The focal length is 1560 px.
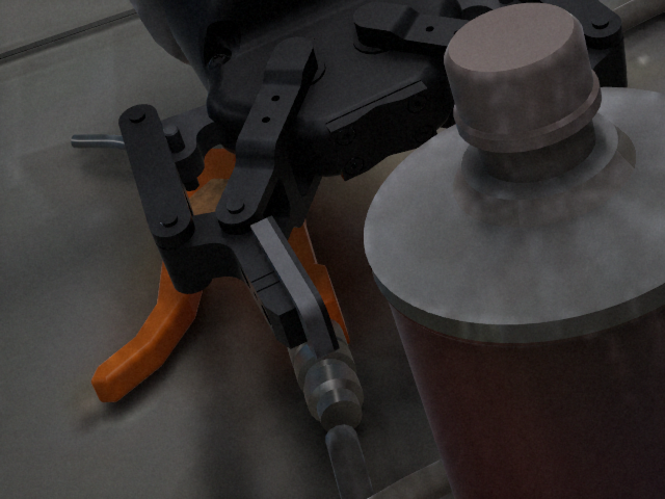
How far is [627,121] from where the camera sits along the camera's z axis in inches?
13.60

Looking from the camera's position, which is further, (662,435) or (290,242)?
(290,242)

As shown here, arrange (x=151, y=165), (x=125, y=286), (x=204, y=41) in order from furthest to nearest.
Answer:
(x=125, y=286) → (x=204, y=41) → (x=151, y=165)

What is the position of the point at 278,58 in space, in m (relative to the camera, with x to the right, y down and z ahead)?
(-0.016, -0.056, 0.457)

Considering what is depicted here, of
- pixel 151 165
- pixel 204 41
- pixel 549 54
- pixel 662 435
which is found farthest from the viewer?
pixel 204 41

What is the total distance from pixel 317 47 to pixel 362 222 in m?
0.153

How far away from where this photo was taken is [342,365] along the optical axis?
0.520 meters

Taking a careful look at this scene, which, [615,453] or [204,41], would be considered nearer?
[615,453]

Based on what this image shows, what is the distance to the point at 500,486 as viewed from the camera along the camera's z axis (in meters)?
0.349

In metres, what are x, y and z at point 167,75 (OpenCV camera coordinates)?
(-0.080, -0.085, 0.759)

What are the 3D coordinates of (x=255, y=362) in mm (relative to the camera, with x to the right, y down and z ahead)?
(-28, 41, 564)

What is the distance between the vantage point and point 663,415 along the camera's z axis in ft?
1.074

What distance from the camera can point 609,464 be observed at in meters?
0.333

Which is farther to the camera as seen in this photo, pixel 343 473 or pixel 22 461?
pixel 22 461

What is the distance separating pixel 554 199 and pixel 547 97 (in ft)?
0.074

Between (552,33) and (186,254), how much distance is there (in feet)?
0.498

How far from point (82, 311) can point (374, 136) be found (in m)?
0.208

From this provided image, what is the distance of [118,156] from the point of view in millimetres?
710

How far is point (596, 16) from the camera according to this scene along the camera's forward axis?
45.0cm

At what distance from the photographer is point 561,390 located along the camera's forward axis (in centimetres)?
32.1

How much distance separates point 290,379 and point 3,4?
41.7cm

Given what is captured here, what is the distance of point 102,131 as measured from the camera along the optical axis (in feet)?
2.405
